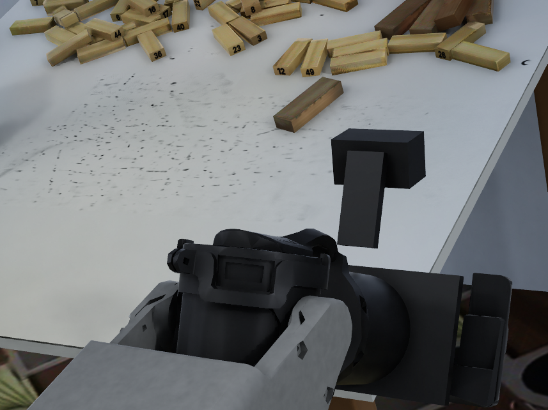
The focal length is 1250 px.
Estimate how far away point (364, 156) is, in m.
0.63
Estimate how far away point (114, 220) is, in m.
1.06
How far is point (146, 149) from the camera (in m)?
1.14
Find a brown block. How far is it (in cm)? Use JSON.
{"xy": [307, 106], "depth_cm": 108.9}
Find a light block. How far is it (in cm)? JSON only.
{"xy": [129, 40], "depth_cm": 130.3}
